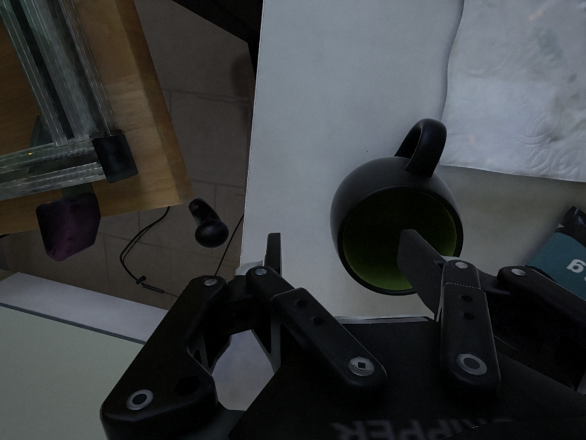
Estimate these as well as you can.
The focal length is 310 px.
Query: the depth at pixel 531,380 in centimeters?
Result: 8 centimeters.
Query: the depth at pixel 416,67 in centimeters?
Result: 28 centimeters.
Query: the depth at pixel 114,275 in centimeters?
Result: 140 centimeters.
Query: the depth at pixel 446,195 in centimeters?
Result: 22 centimeters.
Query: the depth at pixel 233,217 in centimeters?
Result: 121 centimeters.
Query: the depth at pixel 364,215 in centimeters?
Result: 33 centimeters.
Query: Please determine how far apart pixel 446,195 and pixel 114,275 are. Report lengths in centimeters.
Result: 151 centimeters.
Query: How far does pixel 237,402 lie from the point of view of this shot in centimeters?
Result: 98 centimeters.
